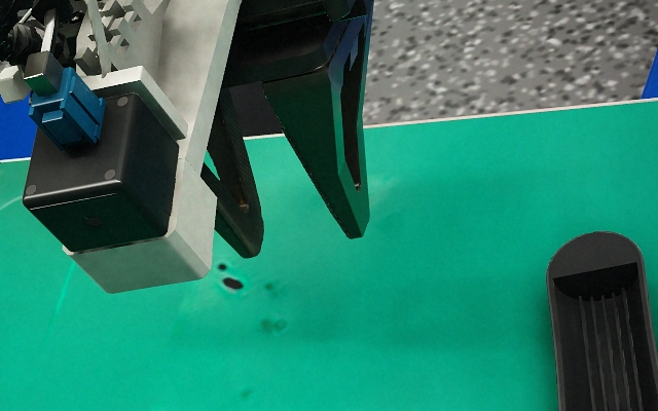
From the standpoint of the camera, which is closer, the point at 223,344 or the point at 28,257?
the point at 223,344

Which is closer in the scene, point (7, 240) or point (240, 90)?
point (7, 240)

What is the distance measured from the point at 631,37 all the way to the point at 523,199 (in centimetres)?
151.4

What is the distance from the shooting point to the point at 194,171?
0.38 m

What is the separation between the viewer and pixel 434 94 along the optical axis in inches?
80.34

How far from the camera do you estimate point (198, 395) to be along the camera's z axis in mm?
525

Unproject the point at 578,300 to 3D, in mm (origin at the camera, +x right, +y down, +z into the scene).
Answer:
(84, 32, 489)

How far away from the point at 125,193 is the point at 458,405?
0.590 ft

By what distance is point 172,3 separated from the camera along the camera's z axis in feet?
1.33

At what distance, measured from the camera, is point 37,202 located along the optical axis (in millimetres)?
353

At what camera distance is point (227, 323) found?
0.55m

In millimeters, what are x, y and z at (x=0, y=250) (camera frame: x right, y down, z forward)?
(-139, 19, 618)

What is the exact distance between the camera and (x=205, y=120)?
0.38m

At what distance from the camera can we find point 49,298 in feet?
1.92

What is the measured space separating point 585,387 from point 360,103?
0.12 m

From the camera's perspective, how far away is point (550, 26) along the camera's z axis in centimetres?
207.2

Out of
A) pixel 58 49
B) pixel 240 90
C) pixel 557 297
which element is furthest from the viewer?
pixel 240 90

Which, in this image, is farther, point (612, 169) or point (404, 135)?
point (404, 135)

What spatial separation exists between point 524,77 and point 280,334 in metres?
1.52

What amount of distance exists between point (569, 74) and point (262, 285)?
4.878 feet

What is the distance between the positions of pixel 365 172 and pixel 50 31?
0.513 ft

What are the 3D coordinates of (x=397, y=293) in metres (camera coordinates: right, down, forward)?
(0.025, 0.032, 0.530)

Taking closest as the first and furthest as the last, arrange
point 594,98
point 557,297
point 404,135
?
point 557,297, point 404,135, point 594,98
